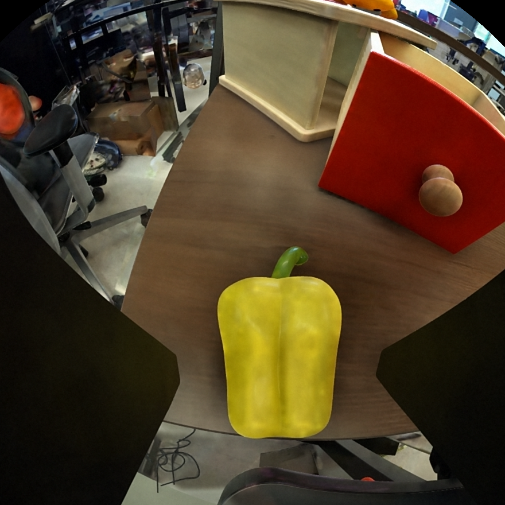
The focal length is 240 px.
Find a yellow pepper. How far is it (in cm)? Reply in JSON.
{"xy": [293, 350], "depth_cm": 7.0}
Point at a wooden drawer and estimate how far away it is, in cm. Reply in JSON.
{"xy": [412, 161], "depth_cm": 9.1}
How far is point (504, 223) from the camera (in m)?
0.149
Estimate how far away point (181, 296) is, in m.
0.118
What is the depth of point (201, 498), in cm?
61.4
